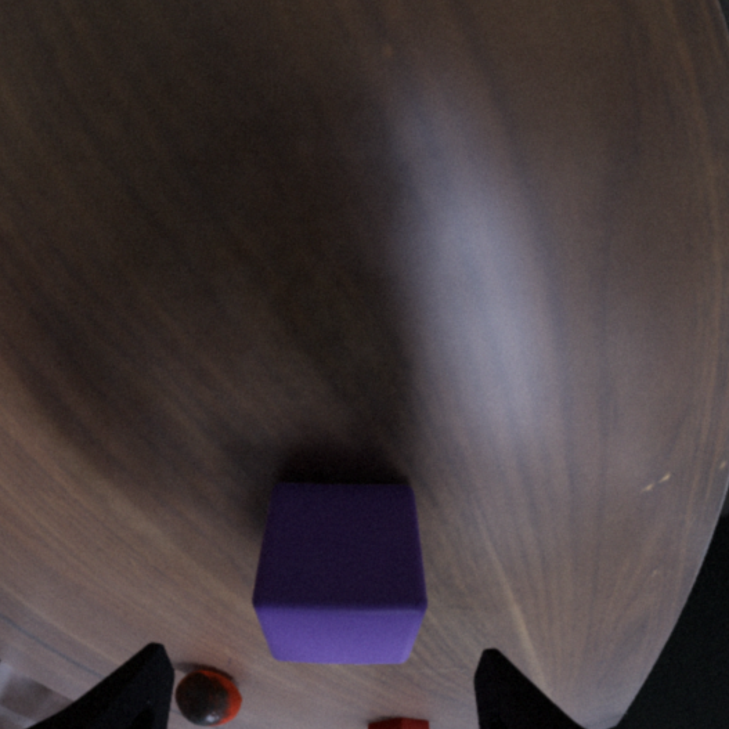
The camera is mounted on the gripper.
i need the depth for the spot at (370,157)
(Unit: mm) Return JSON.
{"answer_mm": 77}
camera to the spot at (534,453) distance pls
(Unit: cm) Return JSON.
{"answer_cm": 12.0}
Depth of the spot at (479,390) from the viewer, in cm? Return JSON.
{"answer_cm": 10.7}
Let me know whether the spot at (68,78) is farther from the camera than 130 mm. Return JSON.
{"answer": false}
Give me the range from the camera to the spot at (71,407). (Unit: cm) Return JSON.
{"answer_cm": 10.8}
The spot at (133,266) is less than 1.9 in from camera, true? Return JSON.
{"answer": false}
